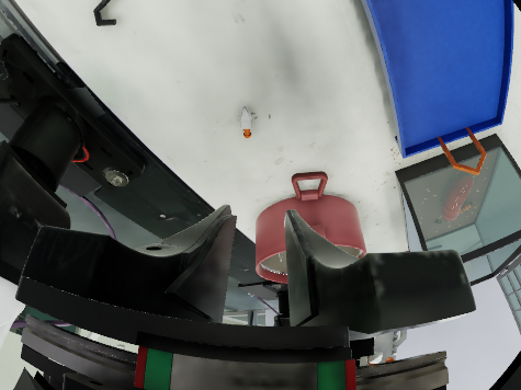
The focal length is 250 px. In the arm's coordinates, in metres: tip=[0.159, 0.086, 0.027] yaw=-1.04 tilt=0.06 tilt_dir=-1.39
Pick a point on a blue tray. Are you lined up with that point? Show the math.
Blue tray: at (432, 34)
Spot straight below the gripper: (260, 109)
Error right in the image ≈ 0.117 m
Error up in the image ≈ 0.089 m
Image right, in the arm's axes = (cos(yaw), sin(yaw)) = (cos(-1.04), sin(-1.04)) = (0.506, -0.862)
Image up, in the arm's axes = (-sin(yaw), cos(yaw)) = (0.862, 0.506)
Move = error right × image right + error up × image up = 0.117 × (0.506, -0.862) + 0.089 × (0.862, 0.506) = (0.136, -0.056) m
Goal = tip + move = (0.159, 0.086) + (0.136, -0.056) = (0.295, 0.030) m
Distance to move = √(0.136² + (-0.056)²) = 0.147 m
Lined up (within 0.02 m)? 0.147 ≥ 0.02, so no
